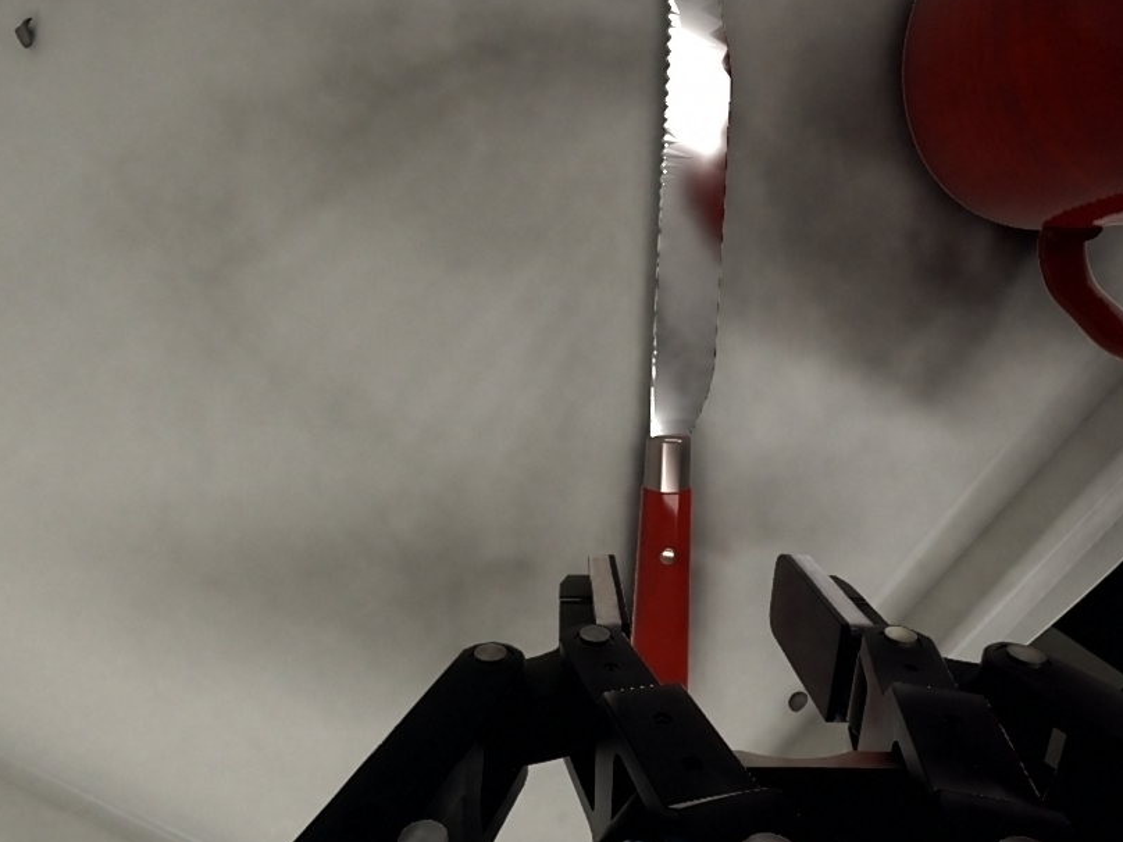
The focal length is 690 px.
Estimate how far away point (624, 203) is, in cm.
17.3
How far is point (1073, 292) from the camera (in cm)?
15.6
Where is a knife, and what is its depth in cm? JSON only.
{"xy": [655, 642], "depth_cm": 19.6}
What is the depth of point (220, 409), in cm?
18.8
